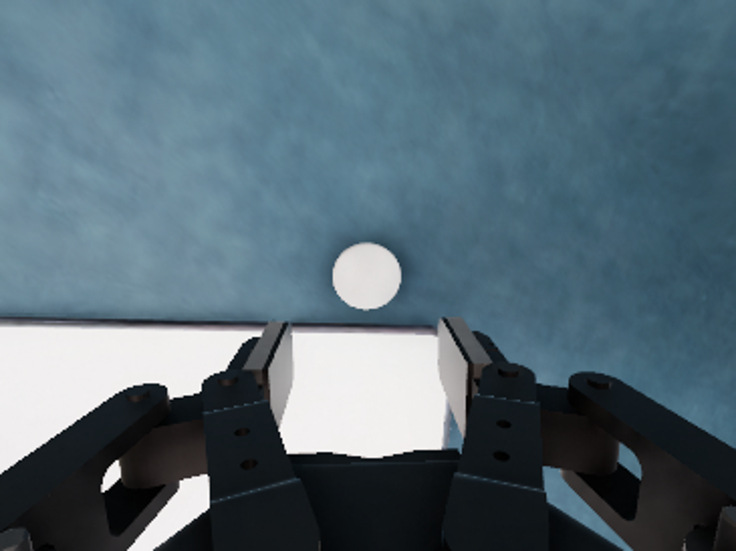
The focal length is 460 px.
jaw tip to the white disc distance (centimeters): 4.8
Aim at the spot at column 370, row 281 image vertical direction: up
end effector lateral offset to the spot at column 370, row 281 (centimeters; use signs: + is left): -0.3
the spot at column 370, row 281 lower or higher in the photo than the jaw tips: higher
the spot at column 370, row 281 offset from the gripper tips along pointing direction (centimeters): 4.7
